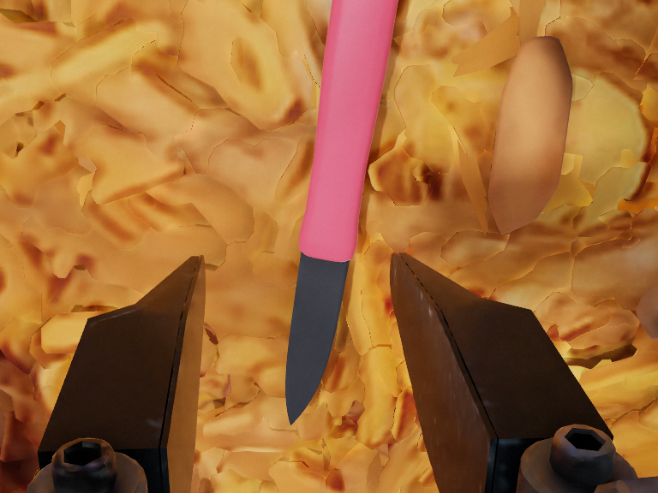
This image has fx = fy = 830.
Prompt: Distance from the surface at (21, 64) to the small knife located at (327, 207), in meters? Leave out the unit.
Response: 0.103

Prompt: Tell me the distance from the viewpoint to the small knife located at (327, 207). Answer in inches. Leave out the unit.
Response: 9.8

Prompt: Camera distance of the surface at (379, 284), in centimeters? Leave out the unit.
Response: 27.1

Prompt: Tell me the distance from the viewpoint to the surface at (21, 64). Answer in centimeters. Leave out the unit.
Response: 25.0

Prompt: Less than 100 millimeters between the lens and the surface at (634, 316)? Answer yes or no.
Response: No.

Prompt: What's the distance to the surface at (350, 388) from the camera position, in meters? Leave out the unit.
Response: 0.300

